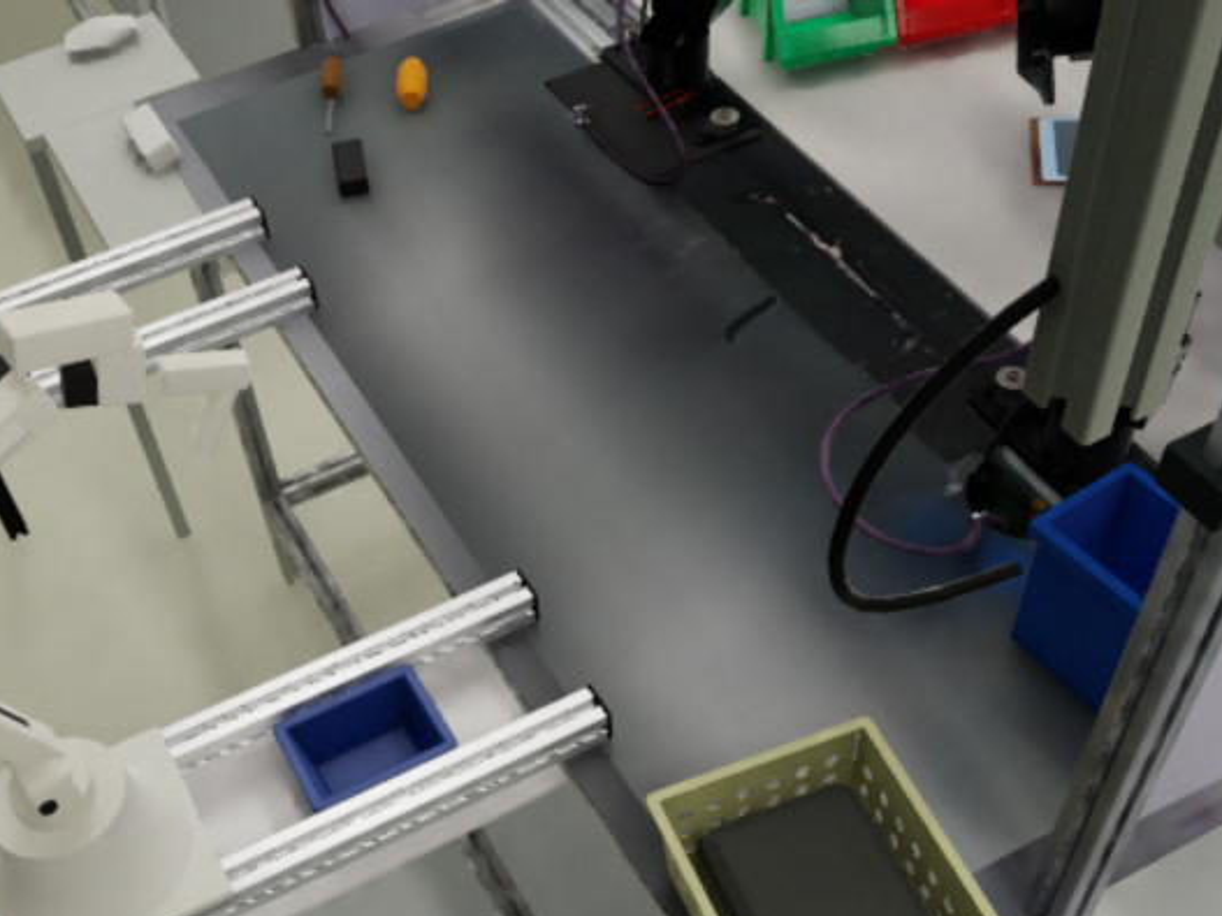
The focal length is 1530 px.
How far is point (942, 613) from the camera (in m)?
1.121
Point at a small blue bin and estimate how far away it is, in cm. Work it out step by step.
Position in the image: (353, 740)
Endpoints: (292, 770), (435, 702)
Size in pixels = sqrt((435 - 292)**2 + (770 - 702)**2) = 158 px
Real size ~ 11.1 cm
Distance = focal length * real size / size in pixels = 1530 * 11.1 / 158 = 107.5 cm
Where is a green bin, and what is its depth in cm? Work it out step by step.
Position in the image: (863, 28)
Endpoints: (761, 35), (896, 35)
Size in pixels = 896 - 761 = 135 px
Real size ~ 13.3 cm
Distance = focal length * real size / size in pixels = 1530 * 13.3 / 135 = 150.7 cm
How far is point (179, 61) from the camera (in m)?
1.663
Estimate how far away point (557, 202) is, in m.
1.451
